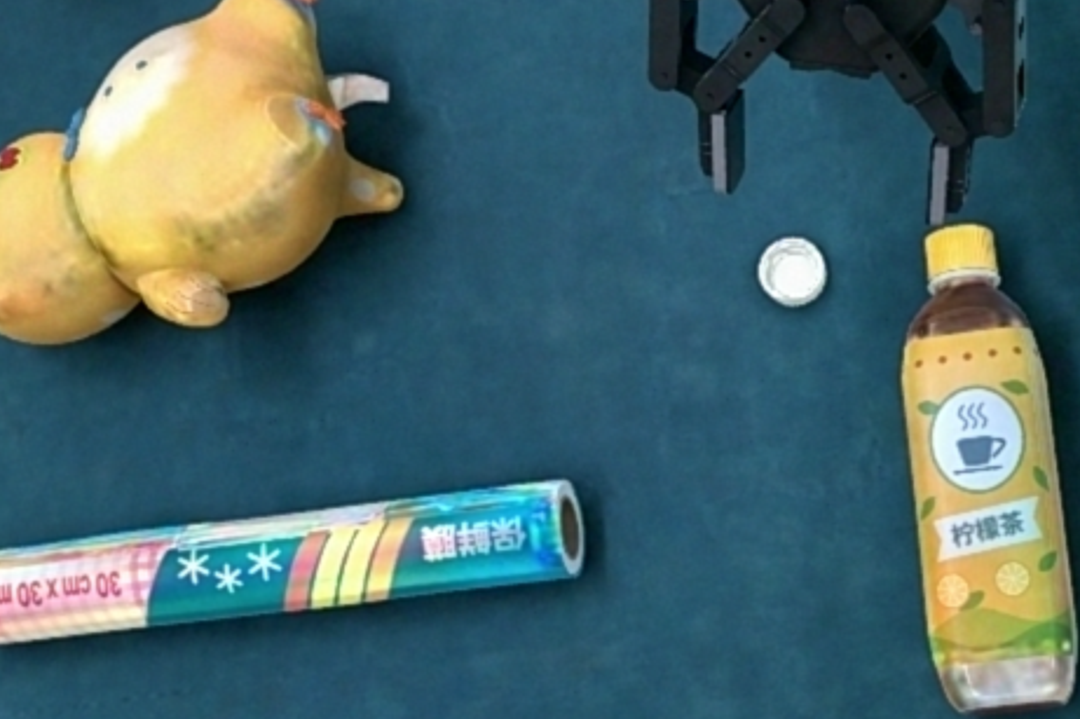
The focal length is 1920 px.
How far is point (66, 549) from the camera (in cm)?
88.9
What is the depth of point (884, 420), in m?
0.872
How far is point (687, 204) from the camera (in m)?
0.910
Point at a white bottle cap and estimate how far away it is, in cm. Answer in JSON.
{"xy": [797, 277], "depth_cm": 89.1}
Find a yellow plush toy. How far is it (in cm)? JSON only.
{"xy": [186, 113], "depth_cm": 83.9}
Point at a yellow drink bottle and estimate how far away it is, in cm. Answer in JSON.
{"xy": [1003, 492], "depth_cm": 79.4}
